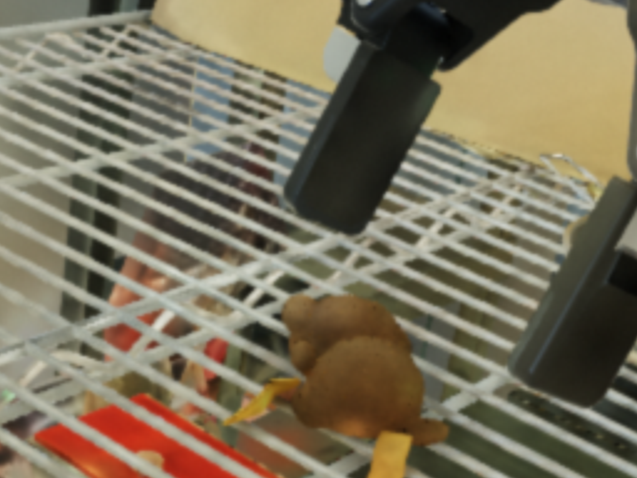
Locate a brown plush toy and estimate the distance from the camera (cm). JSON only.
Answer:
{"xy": [379, 362], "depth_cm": 43.3}

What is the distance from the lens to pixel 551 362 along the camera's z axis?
0.757 feet

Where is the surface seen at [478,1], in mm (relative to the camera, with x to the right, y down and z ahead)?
(32, -48, 283)

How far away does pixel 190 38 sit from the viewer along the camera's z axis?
31.81 inches

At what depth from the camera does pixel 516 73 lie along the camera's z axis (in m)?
0.70

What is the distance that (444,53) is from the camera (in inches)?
11.56

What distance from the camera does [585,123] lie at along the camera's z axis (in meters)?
0.68

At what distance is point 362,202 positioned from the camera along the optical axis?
297 mm

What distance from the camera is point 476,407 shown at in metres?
1.25

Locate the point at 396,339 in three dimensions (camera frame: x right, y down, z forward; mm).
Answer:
(26, 33, 463)

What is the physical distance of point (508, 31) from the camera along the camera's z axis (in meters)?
0.71
